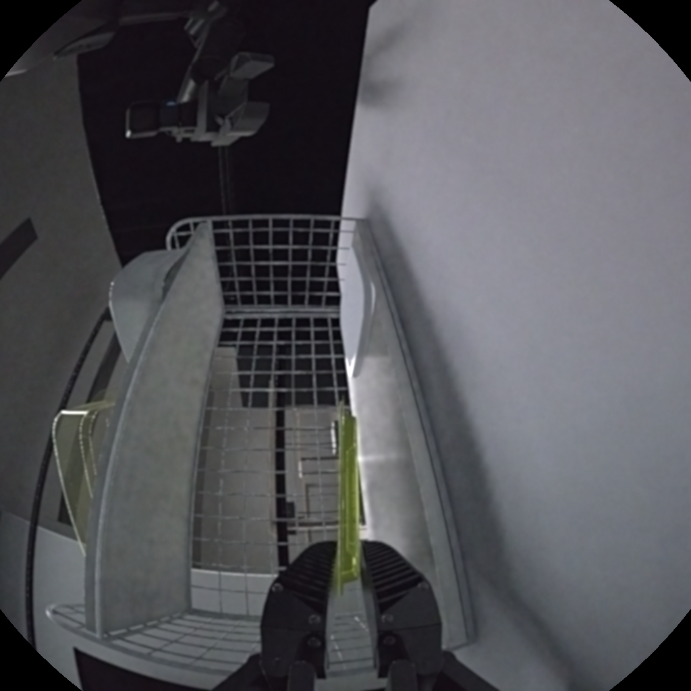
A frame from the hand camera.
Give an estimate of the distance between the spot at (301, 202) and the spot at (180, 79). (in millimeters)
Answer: 755
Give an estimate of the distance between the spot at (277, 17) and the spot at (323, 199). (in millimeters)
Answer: 802
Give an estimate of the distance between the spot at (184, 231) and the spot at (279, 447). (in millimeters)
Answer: 1045
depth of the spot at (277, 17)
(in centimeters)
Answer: 54.4
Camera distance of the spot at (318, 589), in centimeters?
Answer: 8.6
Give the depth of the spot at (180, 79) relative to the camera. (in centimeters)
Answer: 67.0
